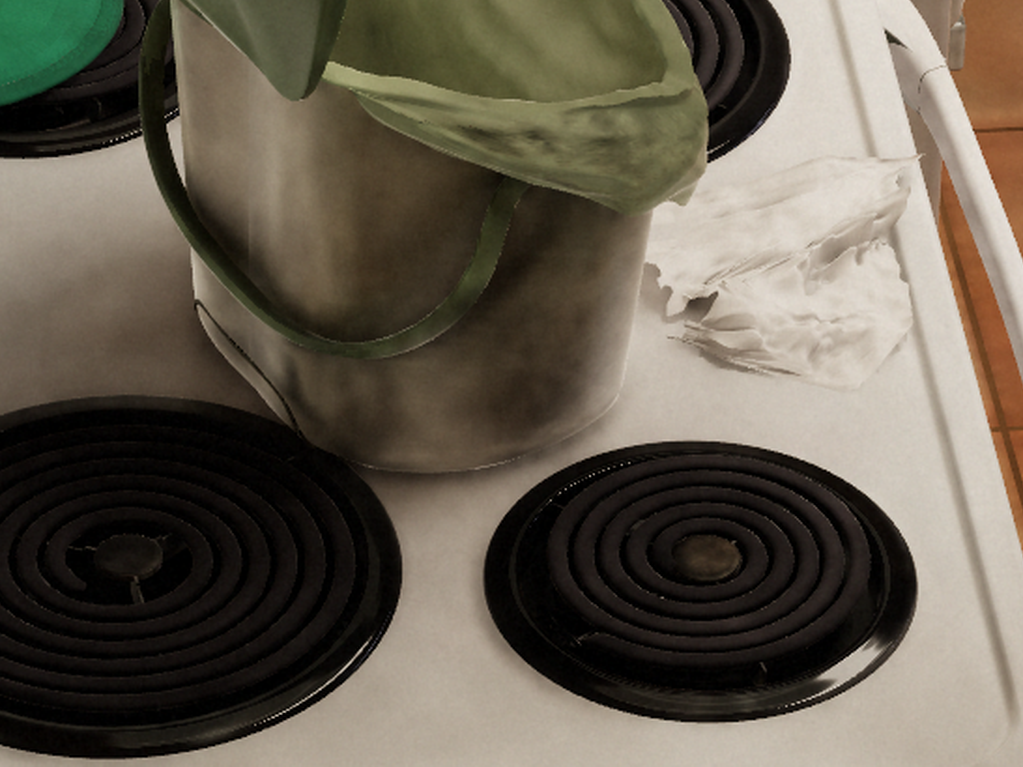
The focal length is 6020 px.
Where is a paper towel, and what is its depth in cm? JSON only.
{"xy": [859, 204], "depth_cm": 288.7}
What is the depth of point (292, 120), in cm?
264.2
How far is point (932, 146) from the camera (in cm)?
357.6
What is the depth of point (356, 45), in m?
2.843
